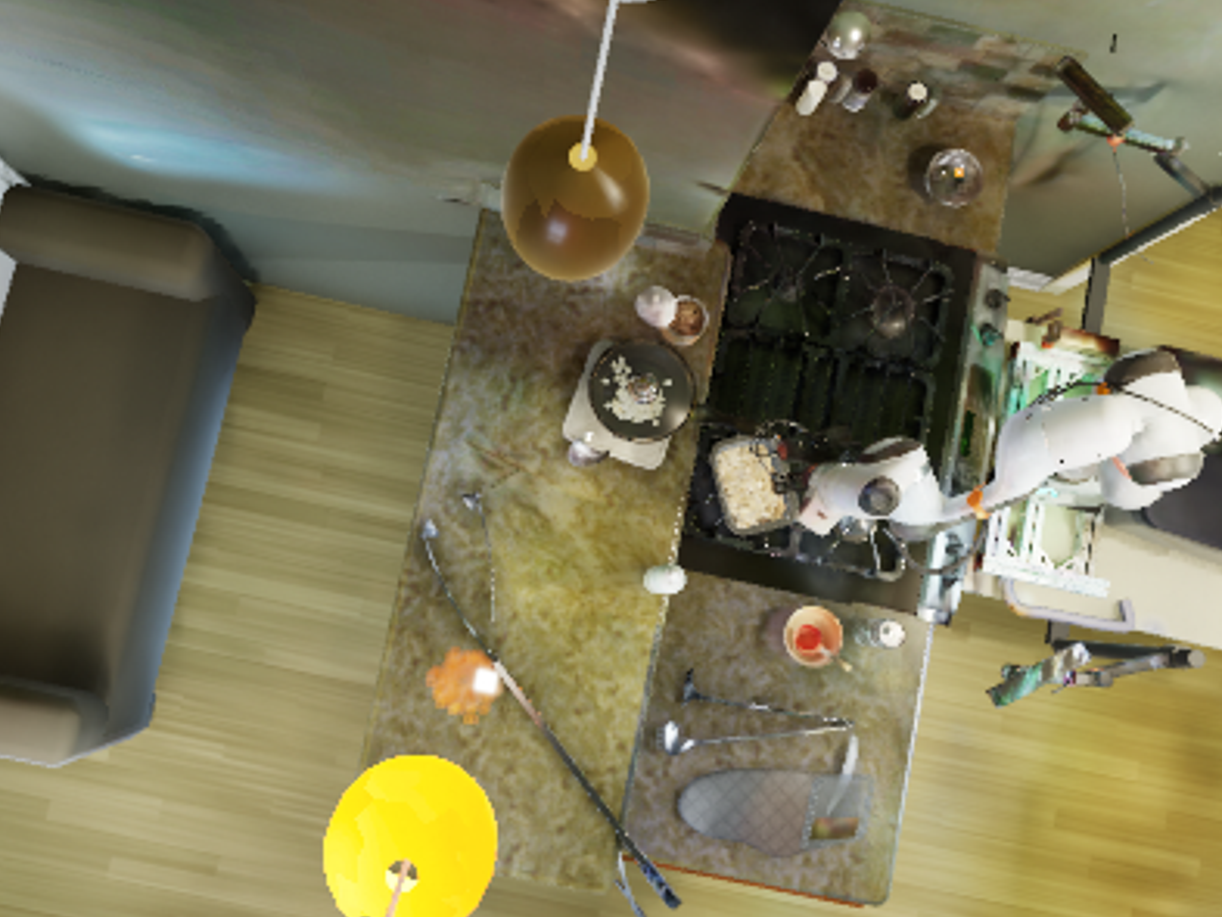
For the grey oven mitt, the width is 0.15 meters.
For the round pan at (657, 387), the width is 0.19 meters.
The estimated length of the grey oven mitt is 0.25 meters.
